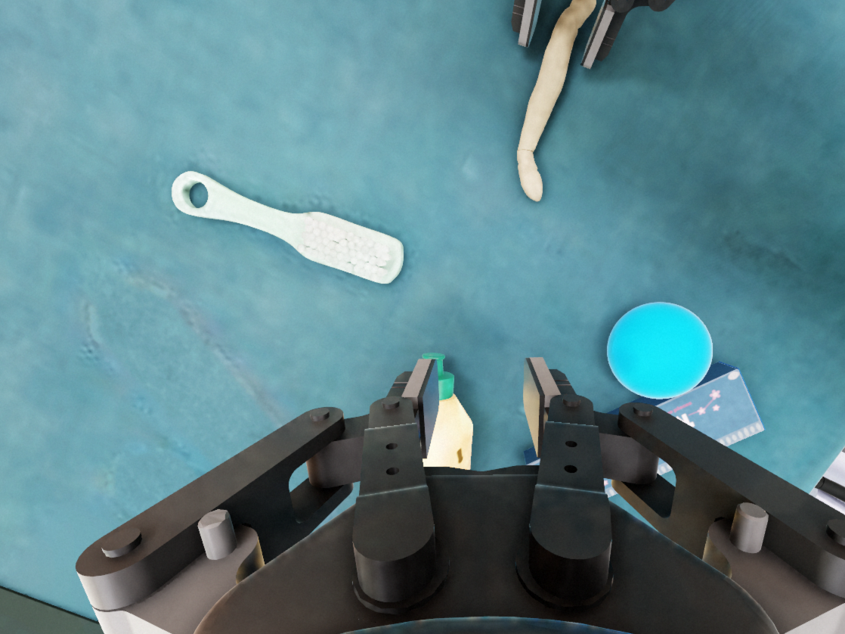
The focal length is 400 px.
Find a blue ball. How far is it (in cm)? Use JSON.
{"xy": [669, 367], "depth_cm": 23.6}
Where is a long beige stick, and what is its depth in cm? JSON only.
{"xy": [540, 94], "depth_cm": 25.7}
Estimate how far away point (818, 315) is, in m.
0.290
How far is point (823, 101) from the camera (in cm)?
26.7
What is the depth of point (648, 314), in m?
0.248
